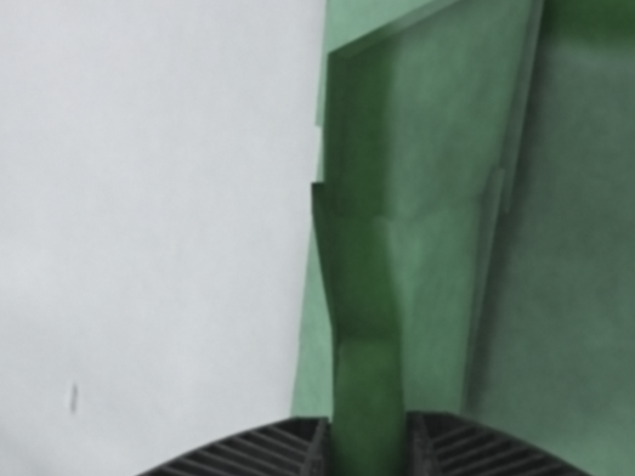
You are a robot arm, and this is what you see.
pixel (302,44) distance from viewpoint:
27.4 cm
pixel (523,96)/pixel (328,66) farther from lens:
pixel (523,96)
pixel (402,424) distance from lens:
15.1 cm
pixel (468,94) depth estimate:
17.8 cm
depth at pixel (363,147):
15.4 cm
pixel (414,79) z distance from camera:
16.0 cm
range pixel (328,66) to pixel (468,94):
4.3 cm
